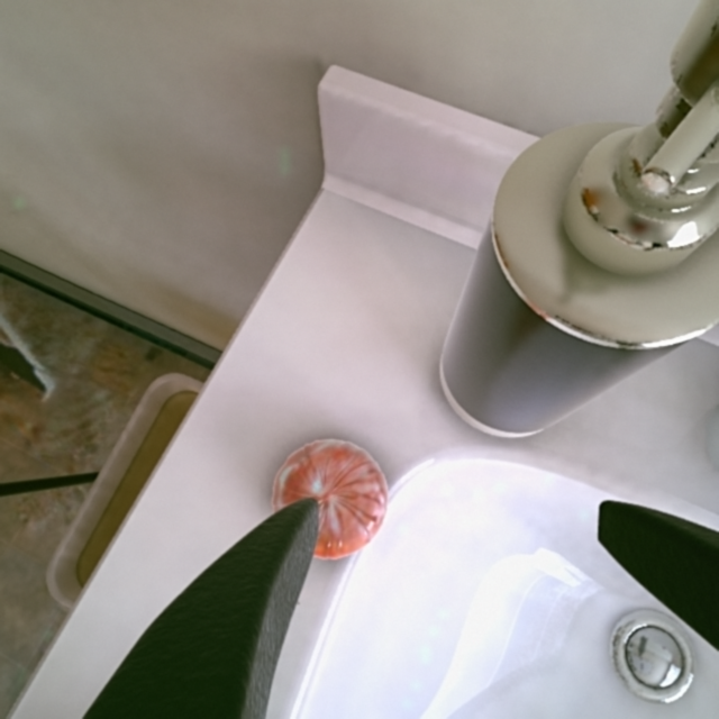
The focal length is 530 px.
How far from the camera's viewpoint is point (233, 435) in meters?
0.257

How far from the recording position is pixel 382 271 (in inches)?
11.12

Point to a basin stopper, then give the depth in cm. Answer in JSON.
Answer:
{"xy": [661, 652], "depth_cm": 33.6}

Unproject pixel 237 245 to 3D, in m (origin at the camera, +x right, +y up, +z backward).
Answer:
(-0.116, 0.109, -0.504)

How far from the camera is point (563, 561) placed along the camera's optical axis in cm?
34.5

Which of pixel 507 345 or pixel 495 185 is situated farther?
pixel 495 185

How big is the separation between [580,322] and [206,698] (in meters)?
0.107

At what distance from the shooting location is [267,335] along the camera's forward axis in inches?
10.74

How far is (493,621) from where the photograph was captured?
0.326 meters

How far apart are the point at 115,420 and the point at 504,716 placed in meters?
1.056

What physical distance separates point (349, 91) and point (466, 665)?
31.8 cm

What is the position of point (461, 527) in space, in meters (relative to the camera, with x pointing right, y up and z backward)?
(0.058, -0.097, -0.305)

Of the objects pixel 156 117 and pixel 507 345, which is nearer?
pixel 507 345

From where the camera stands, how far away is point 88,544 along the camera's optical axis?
2.383 feet

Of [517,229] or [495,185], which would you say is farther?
[495,185]

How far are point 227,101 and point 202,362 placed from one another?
941mm

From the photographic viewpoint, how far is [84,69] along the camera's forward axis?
34.6cm

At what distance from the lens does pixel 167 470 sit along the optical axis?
25.3cm
